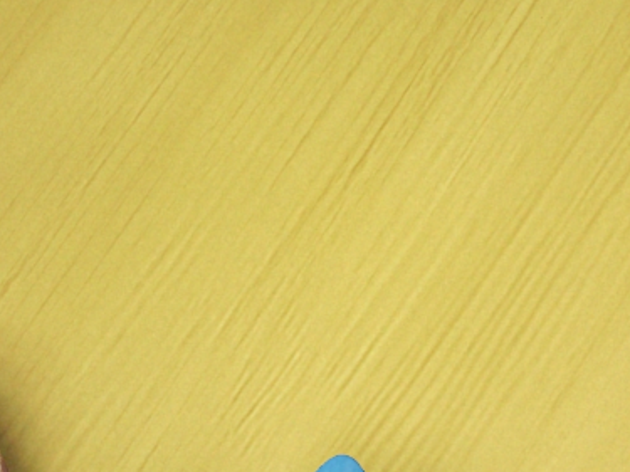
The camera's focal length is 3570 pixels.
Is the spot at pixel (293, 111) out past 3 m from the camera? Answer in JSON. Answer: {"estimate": false}
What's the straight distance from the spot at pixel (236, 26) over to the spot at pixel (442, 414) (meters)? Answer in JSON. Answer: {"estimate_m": 0.2}
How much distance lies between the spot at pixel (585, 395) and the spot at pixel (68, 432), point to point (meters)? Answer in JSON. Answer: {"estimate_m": 0.2}
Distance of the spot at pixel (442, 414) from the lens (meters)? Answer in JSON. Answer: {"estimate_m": 1.4}
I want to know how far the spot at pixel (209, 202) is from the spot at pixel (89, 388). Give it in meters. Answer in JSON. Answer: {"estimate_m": 0.1}
